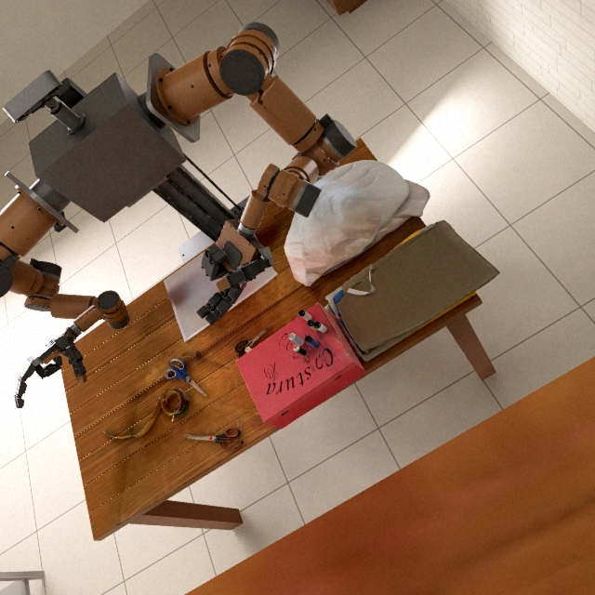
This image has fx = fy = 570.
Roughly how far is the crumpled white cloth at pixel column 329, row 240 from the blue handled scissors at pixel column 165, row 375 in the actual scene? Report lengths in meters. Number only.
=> 0.70
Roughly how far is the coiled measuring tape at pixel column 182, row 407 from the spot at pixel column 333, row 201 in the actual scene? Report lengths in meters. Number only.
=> 0.80
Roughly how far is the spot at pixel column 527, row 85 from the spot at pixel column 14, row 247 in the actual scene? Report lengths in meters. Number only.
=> 2.25
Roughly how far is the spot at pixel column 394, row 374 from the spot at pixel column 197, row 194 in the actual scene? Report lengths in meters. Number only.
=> 1.08
